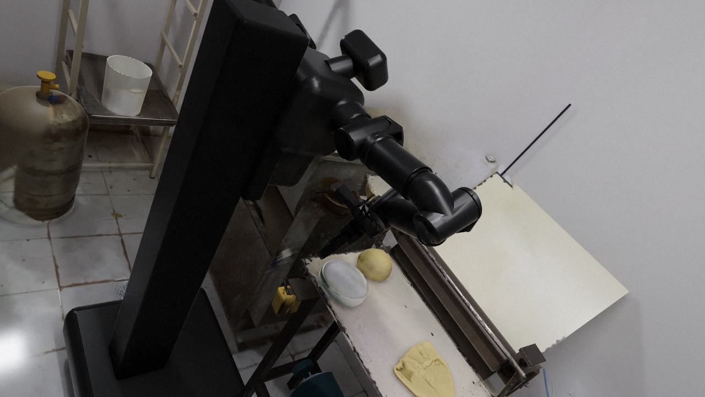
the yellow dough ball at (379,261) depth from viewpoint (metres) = 1.42
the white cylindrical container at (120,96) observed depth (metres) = 2.09
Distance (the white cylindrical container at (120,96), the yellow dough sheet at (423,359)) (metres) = 1.87
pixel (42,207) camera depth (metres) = 2.05
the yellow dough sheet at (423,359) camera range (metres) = 1.26
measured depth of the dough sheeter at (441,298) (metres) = 1.39
